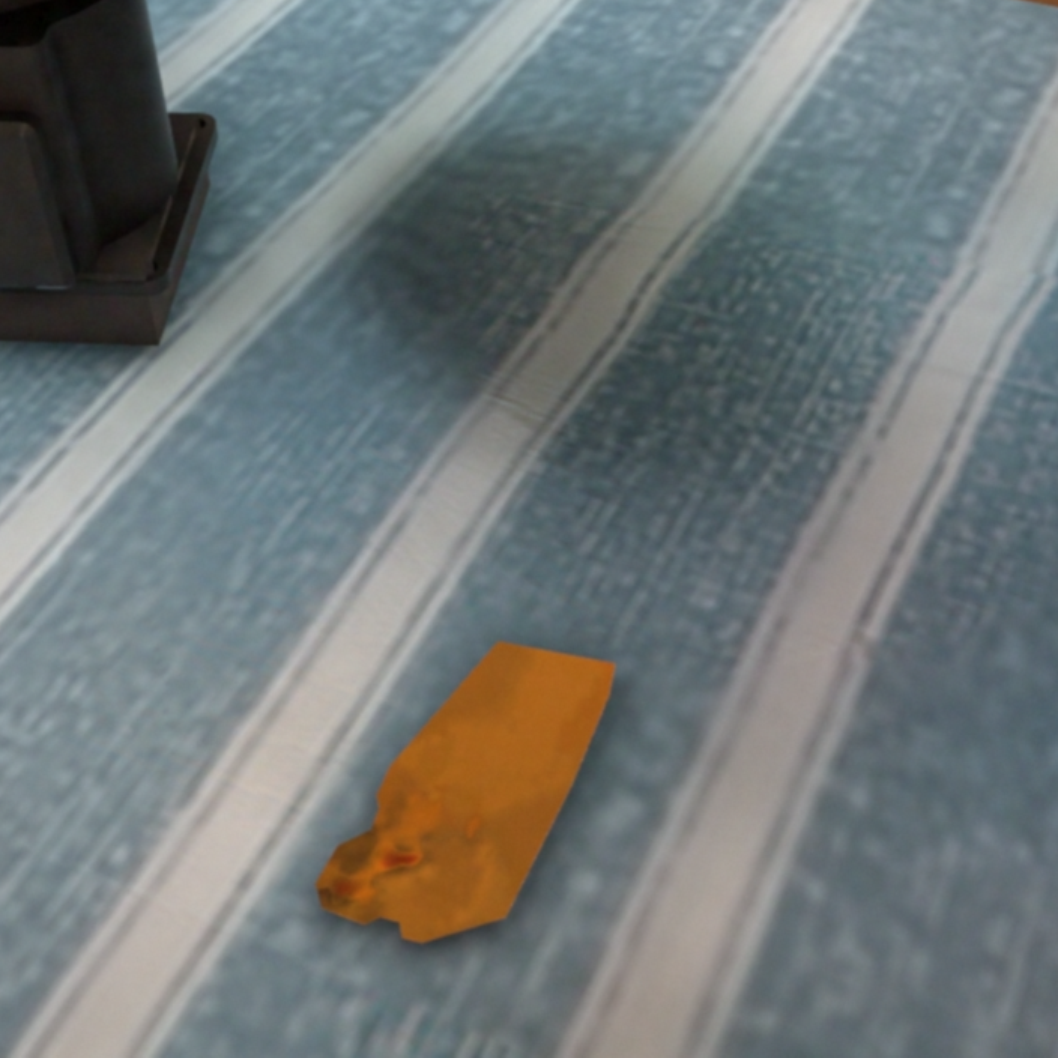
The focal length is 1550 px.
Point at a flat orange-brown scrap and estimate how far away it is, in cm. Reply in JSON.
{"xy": [460, 783], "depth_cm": 26.3}
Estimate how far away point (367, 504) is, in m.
0.314
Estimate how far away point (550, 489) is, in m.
0.314
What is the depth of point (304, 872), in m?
0.258
